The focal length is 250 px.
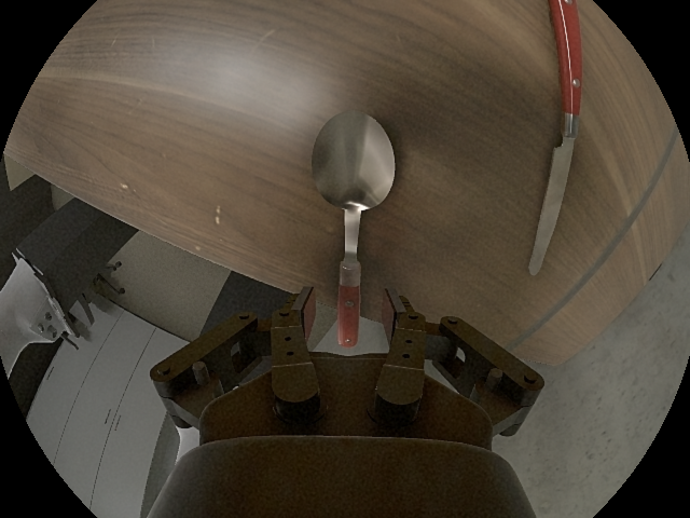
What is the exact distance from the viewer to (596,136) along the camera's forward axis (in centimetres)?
8.8

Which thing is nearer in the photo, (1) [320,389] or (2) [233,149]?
(1) [320,389]

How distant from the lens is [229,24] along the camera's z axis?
7.1 centimetres

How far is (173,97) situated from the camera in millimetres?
92

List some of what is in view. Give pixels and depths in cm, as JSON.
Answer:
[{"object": "red handled utensil", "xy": [345, 161], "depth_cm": 11.2}]

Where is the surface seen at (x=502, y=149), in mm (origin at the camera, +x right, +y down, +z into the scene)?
(88, -61, 108)

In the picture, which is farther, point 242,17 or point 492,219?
point 492,219

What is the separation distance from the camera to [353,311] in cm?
17.2

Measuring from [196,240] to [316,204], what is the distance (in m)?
0.091

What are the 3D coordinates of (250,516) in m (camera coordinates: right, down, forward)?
(-0.009, 0.025, 0.013)

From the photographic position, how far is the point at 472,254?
0.501 feet

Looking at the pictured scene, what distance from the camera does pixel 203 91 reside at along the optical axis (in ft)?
0.304

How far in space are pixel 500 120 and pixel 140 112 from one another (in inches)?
8.13

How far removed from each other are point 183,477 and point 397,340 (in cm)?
7.5

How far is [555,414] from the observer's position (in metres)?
0.255

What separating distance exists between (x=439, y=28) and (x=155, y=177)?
18.2 centimetres

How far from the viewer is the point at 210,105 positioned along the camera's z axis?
98 mm

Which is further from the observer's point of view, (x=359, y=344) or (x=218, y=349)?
(x=359, y=344)
